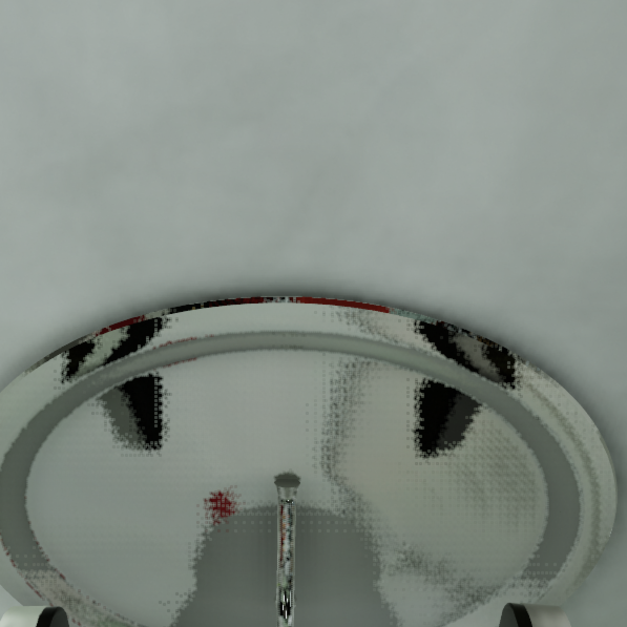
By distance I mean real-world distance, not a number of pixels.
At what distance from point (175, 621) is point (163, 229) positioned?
0.281 ft

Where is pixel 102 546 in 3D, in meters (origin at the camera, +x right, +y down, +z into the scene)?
(-0.034, 0.038, 0.122)

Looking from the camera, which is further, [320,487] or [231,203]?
[320,487]

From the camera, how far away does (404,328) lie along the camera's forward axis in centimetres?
9.0

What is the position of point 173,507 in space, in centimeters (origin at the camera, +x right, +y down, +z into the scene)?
(-2.1, 2.9, 11.3)

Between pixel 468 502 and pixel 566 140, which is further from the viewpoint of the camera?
pixel 468 502

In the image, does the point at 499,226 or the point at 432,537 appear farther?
the point at 432,537

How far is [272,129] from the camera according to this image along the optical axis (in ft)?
0.249

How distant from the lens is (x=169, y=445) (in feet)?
0.345

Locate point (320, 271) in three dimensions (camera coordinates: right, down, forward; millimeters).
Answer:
(1, -5, 88)

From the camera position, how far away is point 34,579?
126mm

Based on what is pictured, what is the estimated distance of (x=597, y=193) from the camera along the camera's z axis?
8.1 centimetres

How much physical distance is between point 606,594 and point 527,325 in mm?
68

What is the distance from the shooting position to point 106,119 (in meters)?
0.075

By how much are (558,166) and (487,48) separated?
1.6 cm

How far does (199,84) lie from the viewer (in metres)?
0.072

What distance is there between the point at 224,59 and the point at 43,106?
19 millimetres

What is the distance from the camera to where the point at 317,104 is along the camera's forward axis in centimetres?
7.4

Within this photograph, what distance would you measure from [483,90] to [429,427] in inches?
1.90

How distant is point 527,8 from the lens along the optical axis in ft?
0.225

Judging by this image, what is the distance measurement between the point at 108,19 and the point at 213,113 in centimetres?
1.3
